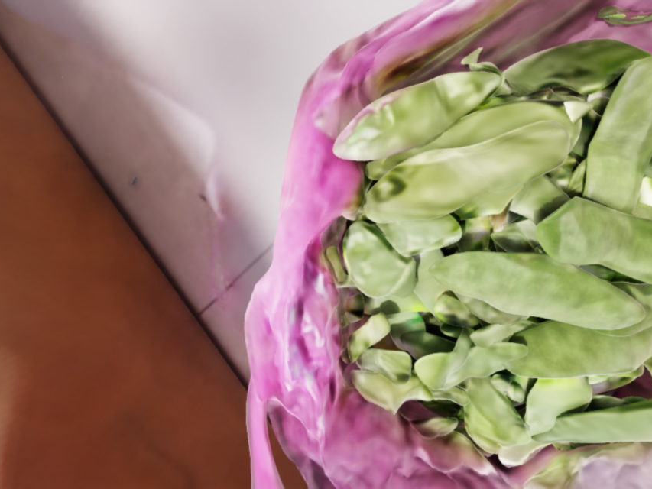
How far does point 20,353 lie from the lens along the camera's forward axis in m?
0.194

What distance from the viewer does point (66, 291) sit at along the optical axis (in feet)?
0.807

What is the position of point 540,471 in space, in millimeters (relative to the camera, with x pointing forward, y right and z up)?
(183, 146, -156)

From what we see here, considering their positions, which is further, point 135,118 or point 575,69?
point 135,118

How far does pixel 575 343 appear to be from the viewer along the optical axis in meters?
0.155

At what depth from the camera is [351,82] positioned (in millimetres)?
128

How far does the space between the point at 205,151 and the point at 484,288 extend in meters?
0.329

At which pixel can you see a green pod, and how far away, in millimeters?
[527, 155], 118 millimeters

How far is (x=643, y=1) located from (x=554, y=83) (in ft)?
0.130

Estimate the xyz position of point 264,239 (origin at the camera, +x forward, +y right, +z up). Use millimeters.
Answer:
(308, -80, 7)

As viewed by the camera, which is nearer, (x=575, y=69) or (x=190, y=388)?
(x=575, y=69)

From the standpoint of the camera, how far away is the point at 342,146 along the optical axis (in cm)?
12.3

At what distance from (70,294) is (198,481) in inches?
9.02

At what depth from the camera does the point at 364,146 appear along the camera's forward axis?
12.3 centimetres

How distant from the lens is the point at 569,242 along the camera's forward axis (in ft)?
0.405

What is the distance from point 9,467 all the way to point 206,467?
5.90 inches

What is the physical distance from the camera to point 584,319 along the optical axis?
14.0 cm

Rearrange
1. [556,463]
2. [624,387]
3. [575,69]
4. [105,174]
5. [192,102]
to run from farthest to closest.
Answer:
[105,174] → [192,102] → [624,387] → [556,463] → [575,69]
